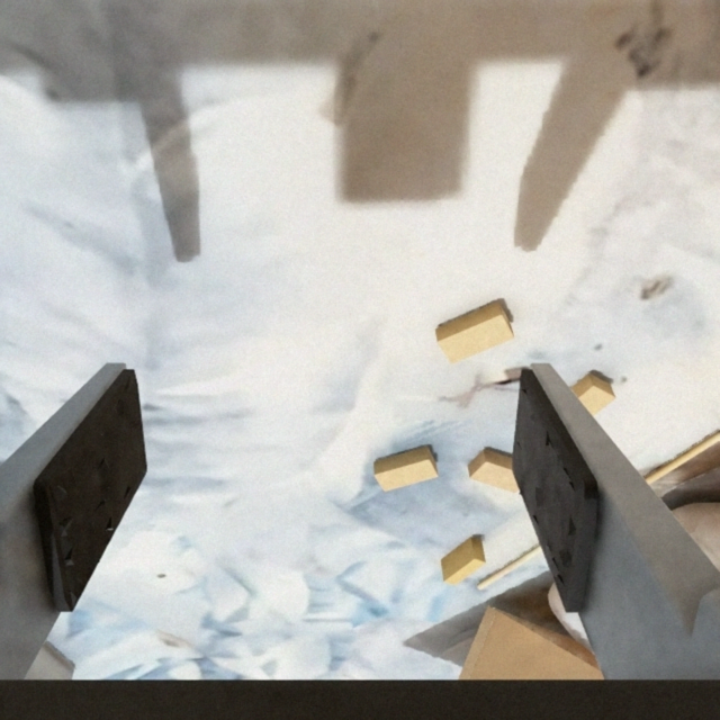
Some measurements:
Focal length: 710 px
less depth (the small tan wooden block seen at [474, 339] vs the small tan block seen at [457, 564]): the small tan wooden block
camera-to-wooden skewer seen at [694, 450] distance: 24.4 cm
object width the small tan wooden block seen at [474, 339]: 1.2 cm
